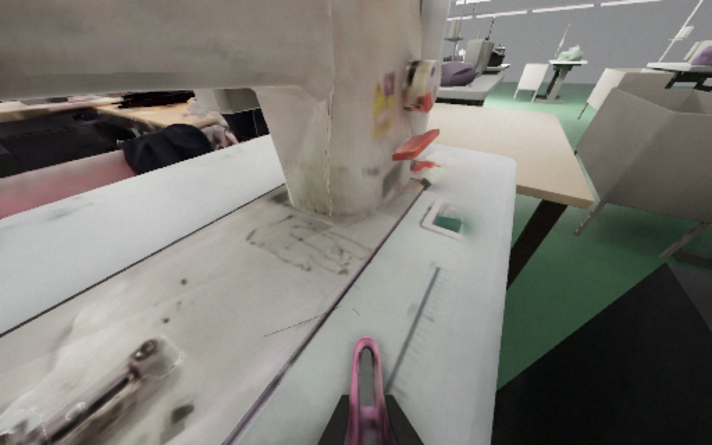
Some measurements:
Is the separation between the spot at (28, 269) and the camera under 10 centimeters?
nope
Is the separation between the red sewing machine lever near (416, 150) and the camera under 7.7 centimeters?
nope
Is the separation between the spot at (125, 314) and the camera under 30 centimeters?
yep
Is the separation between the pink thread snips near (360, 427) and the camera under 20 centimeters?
yep
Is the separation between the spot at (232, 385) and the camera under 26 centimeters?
yep
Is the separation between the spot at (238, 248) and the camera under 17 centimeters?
nope
